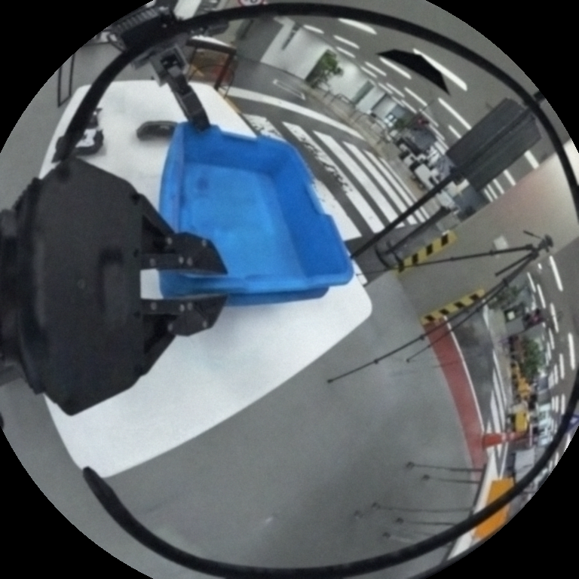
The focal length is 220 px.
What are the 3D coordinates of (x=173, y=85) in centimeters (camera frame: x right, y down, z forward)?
(-18.3, -32.2, 20.6)

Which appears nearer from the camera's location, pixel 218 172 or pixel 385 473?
pixel 218 172

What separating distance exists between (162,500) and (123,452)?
884mm

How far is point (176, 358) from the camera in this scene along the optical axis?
245 millimetres

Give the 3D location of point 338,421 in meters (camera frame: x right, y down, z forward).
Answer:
(0.292, 0.794, 1.137)

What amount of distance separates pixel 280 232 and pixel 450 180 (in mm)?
1277

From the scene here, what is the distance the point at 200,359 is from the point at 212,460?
855 millimetres

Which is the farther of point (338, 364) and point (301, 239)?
point (338, 364)

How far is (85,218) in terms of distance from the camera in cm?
4.5

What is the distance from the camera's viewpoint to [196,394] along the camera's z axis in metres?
0.24

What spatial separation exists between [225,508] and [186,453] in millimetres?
345

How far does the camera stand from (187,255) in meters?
0.13

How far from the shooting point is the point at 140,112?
1.276ft

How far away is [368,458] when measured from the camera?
1105 mm

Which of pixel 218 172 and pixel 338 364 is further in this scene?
pixel 338 364

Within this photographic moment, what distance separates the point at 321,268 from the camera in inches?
12.64

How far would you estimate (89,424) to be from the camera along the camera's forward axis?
146 mm
